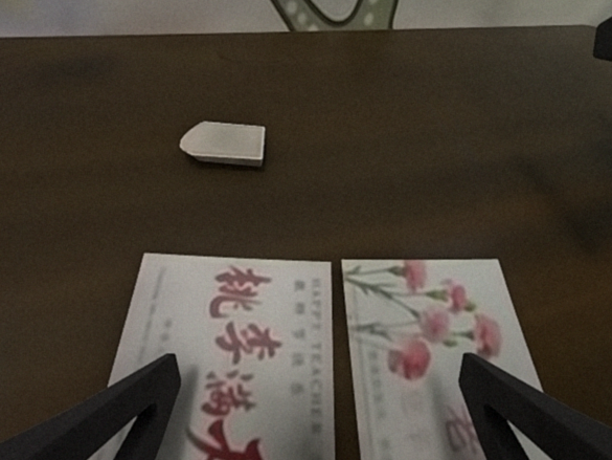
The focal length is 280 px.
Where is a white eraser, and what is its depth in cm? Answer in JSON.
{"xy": [233, 139], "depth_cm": 16.5}
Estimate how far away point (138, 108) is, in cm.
18.0
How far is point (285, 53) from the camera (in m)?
0.224
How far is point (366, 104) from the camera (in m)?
0.209
